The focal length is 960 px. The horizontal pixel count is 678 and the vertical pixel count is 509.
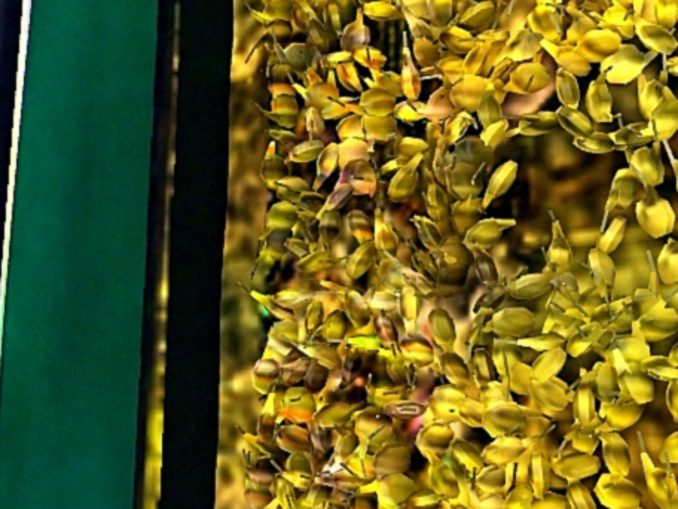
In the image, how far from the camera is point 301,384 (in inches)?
6.85

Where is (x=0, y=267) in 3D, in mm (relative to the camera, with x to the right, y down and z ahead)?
(-84, 3, 231)

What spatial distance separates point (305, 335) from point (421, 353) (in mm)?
23

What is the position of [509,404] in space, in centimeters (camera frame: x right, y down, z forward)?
(2.6, 2.4, 15.7)

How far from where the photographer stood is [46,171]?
211 millimetres

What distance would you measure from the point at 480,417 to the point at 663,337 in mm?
30

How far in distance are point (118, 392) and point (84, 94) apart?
0.069m

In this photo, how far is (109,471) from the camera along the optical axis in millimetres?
197

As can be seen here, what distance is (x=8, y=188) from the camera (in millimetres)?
237

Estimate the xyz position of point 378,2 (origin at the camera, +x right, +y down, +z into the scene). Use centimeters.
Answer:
(0.7, -4.6, 18.3)

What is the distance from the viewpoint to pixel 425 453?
162 millimetres

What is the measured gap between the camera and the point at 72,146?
213mm

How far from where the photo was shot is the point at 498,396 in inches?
6.22

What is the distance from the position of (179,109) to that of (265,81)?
22 millimetres

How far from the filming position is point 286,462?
17.1cm

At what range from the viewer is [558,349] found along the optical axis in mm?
157

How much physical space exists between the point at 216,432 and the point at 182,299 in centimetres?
2.6
